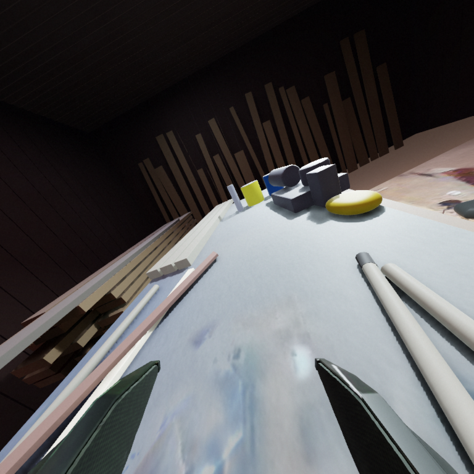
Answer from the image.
Query: Shift needed to aim at the purple-grey machine seen at 316,191, excluding any forward motion? Use a full sentence.
Result: Relative to where the gripper currently aims, the purple-grey machine seen at 316,191 lies 21.8 cm to the right and 17.0 cm up.
Query: What is the lateral distance, with direction, from the gripper tips to the dusty-pink strip seen at 29,446? Use a full sentence.
Result: The lateral shift required before the jaws line up with the dusty-pink strip seen at 29,446 is 22.5 cm to the left.
Query: In the left-right direction, how far is the yellow flattened ellipsoid seen at 348,200 from the fingers? Use a full sentence.
Result: To be in line with the yellow flattened ellipsoid seen at 348,200, the fingertips should slide 23.6 cm to the right.
